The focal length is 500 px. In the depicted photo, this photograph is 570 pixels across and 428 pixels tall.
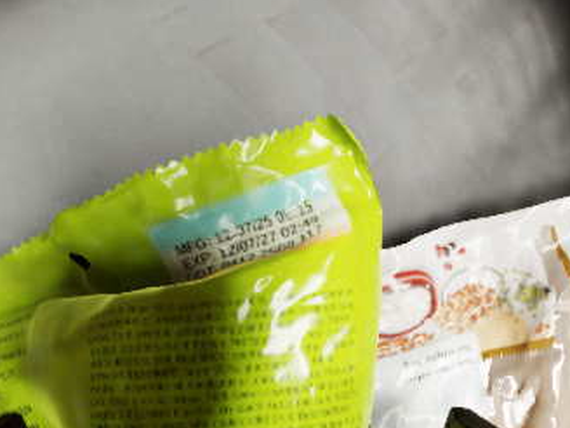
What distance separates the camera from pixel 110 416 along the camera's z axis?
0.284ft

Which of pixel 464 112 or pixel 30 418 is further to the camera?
pixel 464 112

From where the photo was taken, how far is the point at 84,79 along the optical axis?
136 millimetres

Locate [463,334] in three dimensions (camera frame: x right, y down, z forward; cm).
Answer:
(4.7, 3.0, 12.4)

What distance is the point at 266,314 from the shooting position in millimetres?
93

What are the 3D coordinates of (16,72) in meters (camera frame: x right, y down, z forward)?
(-0.080, -0.045, 0.134)

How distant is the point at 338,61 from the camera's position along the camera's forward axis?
0.139 meters

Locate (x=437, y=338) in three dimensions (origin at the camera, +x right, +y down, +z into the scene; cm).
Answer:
(4.0, 3.1, 12.3)

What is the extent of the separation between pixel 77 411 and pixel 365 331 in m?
0.062

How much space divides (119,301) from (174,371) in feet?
0.060

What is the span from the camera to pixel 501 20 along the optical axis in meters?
0.140

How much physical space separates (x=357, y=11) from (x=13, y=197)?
11.6 centimetres

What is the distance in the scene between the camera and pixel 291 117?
0.139 m

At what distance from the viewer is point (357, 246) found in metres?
0.100

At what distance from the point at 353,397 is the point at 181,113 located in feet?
0.291

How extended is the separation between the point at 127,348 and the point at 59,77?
0.088 m

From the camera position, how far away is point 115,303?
9.5 centimetres

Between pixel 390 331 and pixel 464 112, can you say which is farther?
pixel 464 112

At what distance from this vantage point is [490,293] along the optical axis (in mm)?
126

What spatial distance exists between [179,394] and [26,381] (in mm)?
51
